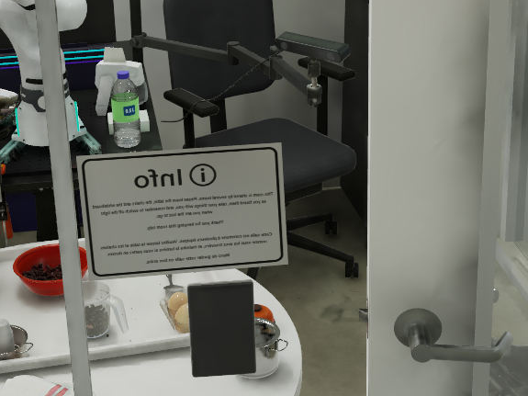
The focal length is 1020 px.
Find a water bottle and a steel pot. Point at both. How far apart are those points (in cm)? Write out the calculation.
Water bottle: at (128, 104), depth ≈ 250.5 cm
Steel pot: at (266, 358), depth ≈ 177.5 cm
Offset in the image plane ≈ 49.0 cm
Depth offset = 250.5 - 177.5 = 73.0 cm
Straight-line distance = √(offset in the image plane² + depth offset²) = √(49.0² + 73.0²) = 87.9 cm
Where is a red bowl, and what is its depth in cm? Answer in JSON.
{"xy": [37, 256], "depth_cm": 216.9}
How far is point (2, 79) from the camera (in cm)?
295.5
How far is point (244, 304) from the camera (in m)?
1.12
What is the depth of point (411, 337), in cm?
139.9
